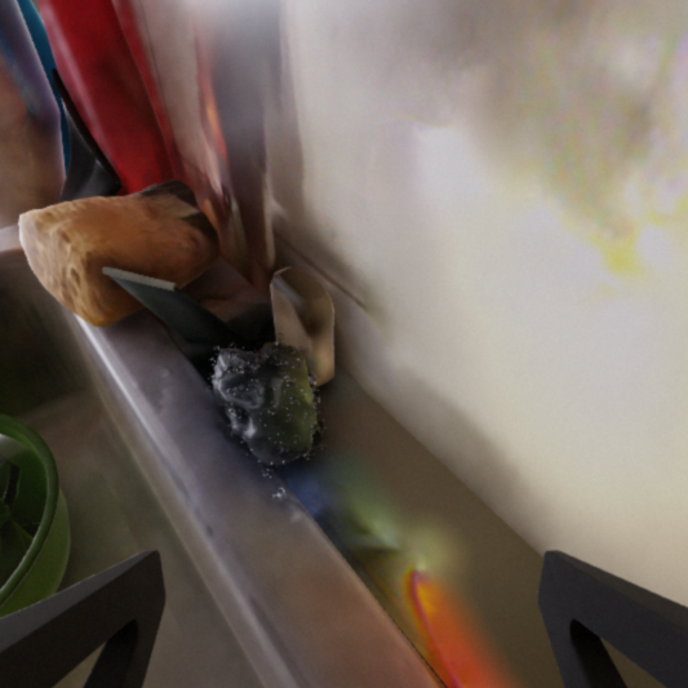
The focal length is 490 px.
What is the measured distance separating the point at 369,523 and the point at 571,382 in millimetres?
105

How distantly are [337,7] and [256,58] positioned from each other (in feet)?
0.217

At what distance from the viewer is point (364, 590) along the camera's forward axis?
0.178 meters

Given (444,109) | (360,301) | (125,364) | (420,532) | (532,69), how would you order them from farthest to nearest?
(125,364)
(360,301)
(420,532)
(444,109)
(532,69)

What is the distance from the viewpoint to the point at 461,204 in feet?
0.544

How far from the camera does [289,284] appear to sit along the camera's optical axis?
24.1 cm

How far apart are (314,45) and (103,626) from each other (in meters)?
0.198

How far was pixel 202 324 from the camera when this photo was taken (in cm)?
27.4

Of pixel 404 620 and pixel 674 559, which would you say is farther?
pixel 404 620

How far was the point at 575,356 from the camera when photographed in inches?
5.94

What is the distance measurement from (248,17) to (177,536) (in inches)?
12.05

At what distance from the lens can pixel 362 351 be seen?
26.0cm

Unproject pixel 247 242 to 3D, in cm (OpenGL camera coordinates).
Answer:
(-6.3, 6.4, -32.8)

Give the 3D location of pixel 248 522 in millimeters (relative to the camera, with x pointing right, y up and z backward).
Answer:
(-40, -76, -200)

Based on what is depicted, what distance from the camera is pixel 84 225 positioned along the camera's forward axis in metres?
0.265

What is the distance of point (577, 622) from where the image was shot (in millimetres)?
90

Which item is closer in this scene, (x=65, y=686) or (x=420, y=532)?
(x=420, y=532)
